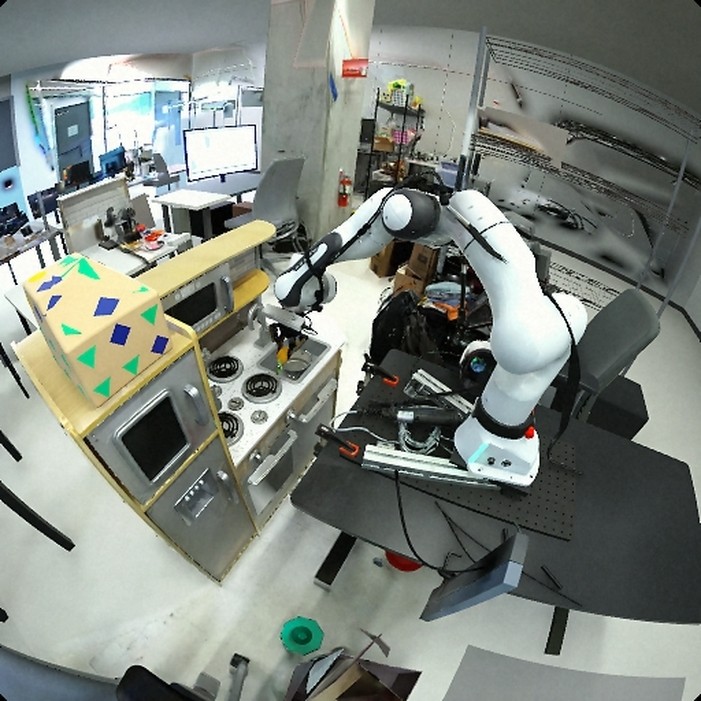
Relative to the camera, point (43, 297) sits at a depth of 13 inches.
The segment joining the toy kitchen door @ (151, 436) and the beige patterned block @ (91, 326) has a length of 9 inches.
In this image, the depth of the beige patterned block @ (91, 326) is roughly 14 inches.
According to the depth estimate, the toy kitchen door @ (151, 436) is 20 inches from the camera.
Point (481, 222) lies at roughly 21 inches from the camera.
